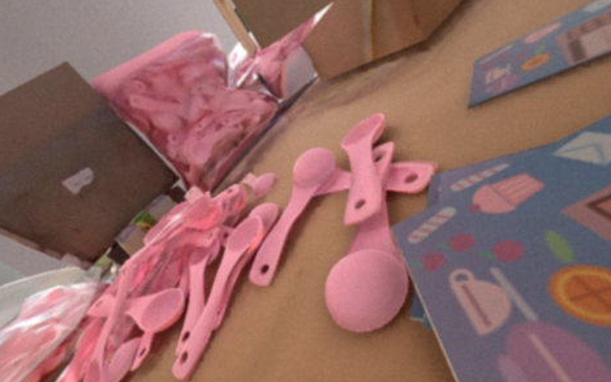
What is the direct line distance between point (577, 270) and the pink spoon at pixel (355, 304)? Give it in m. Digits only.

0.058

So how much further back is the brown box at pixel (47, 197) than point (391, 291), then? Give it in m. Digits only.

0.246

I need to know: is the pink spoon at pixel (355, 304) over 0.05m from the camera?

Yes

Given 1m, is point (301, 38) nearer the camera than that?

Yes

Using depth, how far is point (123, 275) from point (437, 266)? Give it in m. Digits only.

0.248

